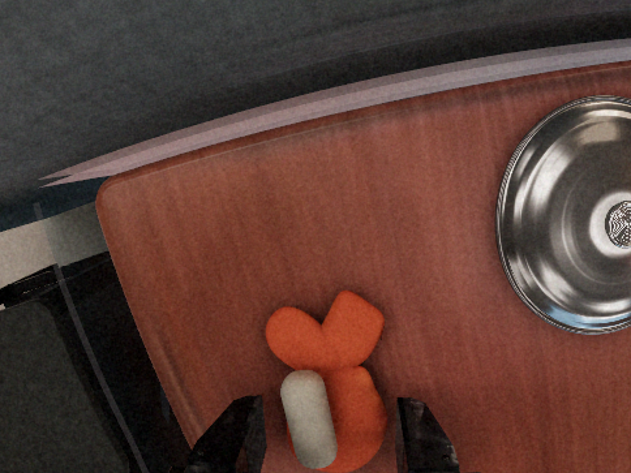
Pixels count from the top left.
The depth at the orange toy at (329, 392) is 18.0 cm.
The 3D distance between the orange toy at (329, 392) and the spot at pixel (485, 258) comes to 7.7 cm.
The silver lid at (629, 226) has a depth from the camera of 15.1 cm.
From the silver lid at (629, 226) to the spot at pixel (391, 356) it is 10.2 cm.
The estimated distance from the spot at pixel (606, 93) to the spot at pixel (605, 188) is 3.9 cm.
